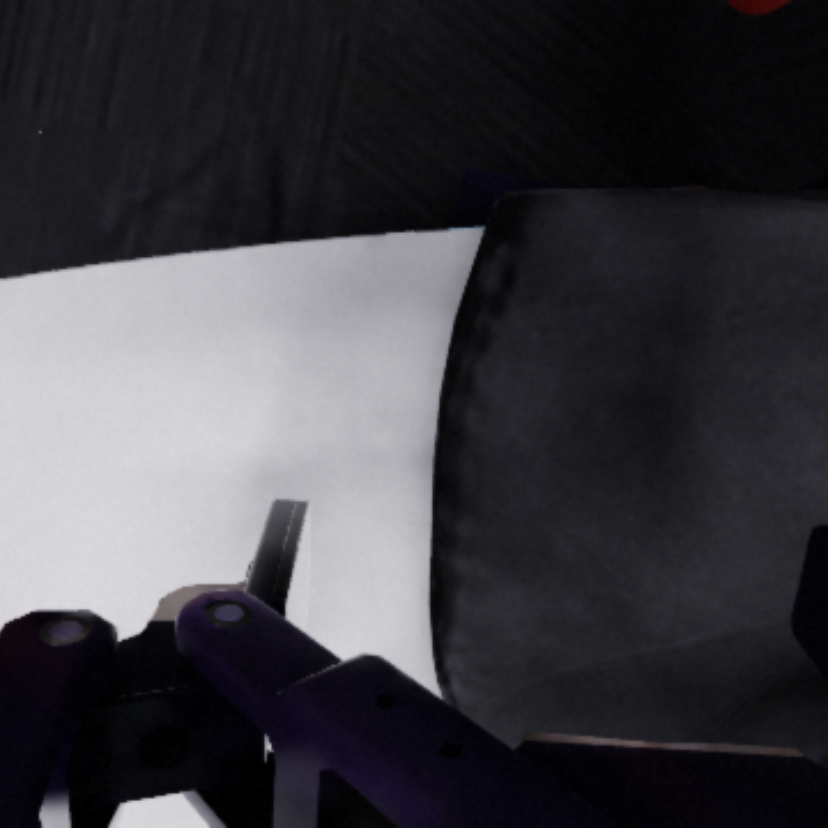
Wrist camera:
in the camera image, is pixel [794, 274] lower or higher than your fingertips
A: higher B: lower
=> A
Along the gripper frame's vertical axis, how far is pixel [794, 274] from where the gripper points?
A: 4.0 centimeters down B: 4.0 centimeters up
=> B
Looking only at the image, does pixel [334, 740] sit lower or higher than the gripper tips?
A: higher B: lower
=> B
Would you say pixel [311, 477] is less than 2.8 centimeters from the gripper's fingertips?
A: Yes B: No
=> B
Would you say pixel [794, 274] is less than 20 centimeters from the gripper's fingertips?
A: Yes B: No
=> A
